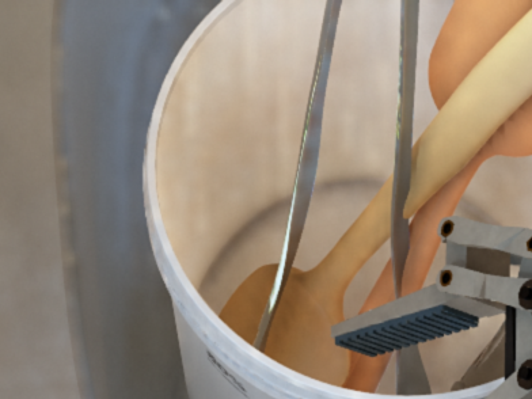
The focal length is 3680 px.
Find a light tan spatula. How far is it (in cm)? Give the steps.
Pixel: (462, 111)
Endpoints: (462, 81), (504, 121)
Size in pixels = sqrt((504 - 462)^2 + (121 - 81)^2) = 58 px
Physical size ≈ 2.2 cm
Distance from the camera = focal length * physical size / size in pixels = 3680 * 2.2 / 58 = 139.6 cm
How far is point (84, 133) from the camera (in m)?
1.487
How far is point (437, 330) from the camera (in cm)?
129.6
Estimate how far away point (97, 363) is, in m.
1.434
